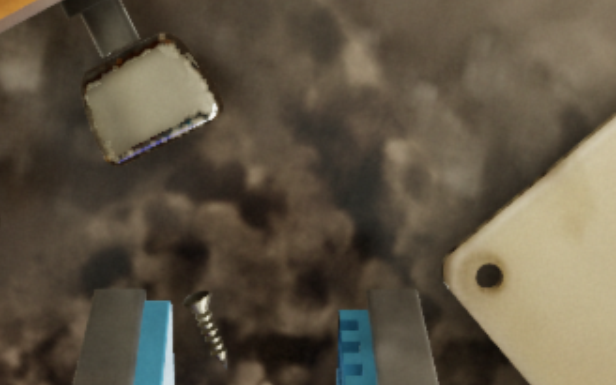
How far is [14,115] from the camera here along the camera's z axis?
185mm

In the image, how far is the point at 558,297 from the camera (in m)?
0.187

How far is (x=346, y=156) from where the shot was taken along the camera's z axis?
0.613 ft

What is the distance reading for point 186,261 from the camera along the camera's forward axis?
188 millimetres

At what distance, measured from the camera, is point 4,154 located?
0.185 m

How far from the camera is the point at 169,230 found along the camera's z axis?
0.614ft

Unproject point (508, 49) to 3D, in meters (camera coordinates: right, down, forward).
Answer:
(0.027, -0.020, 0.186)

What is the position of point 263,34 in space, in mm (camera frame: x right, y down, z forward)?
(-6, -22, 185)

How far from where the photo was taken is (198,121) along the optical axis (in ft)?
0.509

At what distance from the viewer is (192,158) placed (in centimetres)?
18.6

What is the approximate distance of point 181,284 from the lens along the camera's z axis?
0.616 feet

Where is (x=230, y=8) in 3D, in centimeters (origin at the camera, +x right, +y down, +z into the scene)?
(-1.1, -2.5, 18.4)
